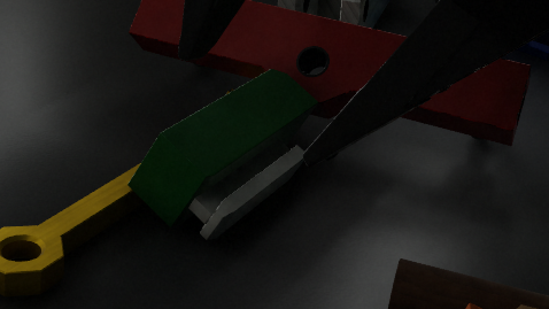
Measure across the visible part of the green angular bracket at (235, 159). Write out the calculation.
Actual size ≈ 3.3 cm
Edges: (197, 111), (266, 197)
Apparent size = √((266 − 197)² + (197 − 111)²) = 110 px
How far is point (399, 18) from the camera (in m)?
0.441
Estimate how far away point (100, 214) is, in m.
0.249
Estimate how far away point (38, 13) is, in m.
0.401
